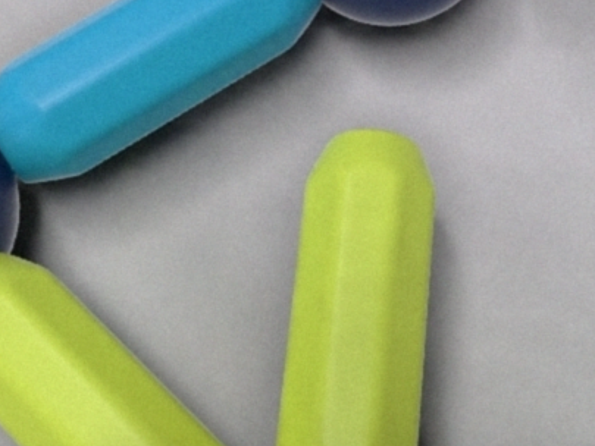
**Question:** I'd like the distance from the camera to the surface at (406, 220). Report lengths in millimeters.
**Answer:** about 149 millimeters

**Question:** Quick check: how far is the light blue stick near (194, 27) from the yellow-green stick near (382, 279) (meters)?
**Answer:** about 0.046 meters

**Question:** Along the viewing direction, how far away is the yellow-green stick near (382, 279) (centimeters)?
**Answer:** about 14.5 centimeters

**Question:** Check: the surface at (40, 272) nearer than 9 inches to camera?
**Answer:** yes

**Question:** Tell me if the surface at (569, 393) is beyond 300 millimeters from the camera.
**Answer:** no

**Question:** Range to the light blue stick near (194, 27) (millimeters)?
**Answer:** about 159 millimeters

